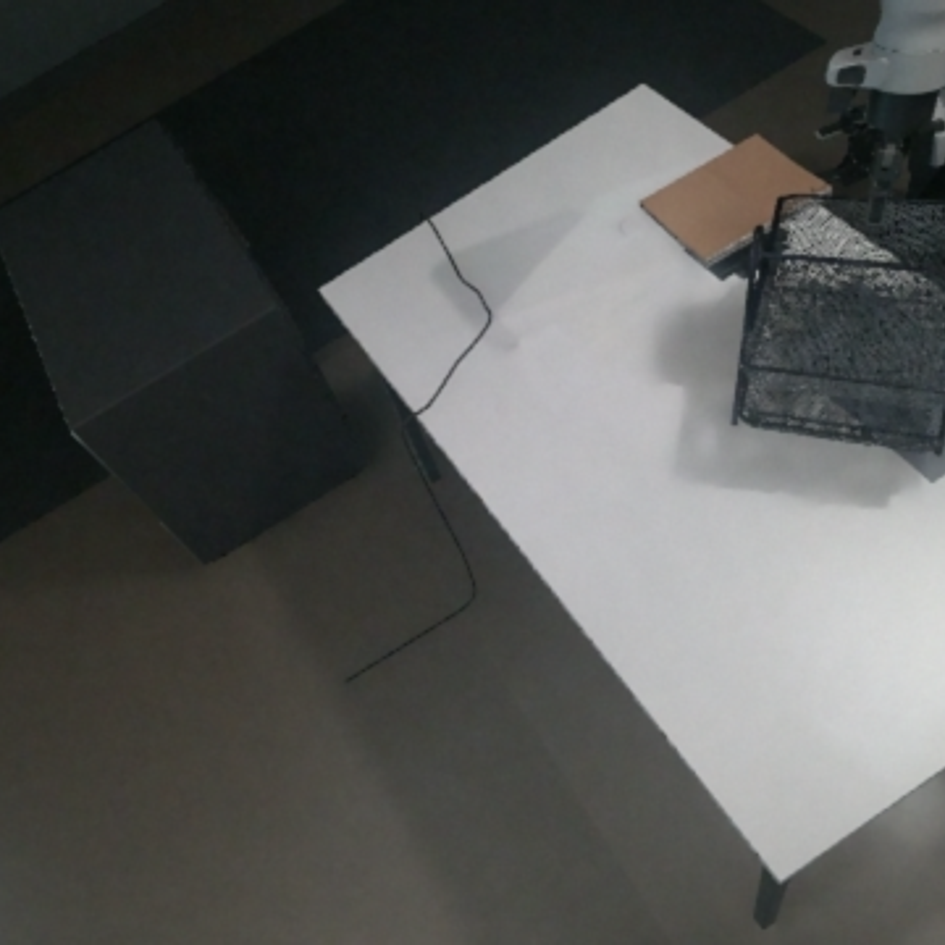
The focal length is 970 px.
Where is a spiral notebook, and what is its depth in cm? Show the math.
Pixel: (707, 221)
Edge pixels: (670, 236), (794, 164)
Size in pixels = √((794 − 670)² + (236 − 164)²) = 143 px
Real size ≈ 25.6 cm
Depth = focal length × real size / size in pixels = 970 × 25.6 / 143 = 173.7 cm
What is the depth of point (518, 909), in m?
1.915
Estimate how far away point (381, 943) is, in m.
1.953
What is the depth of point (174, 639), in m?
2.465
